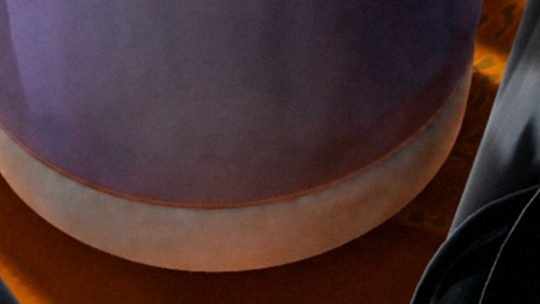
camera range to the spot at (432,289) = 35 cm.
camera depth of the spot at (115,189) = 42 cm.
camera-to-spot at (68,39) distance = 40 cm.
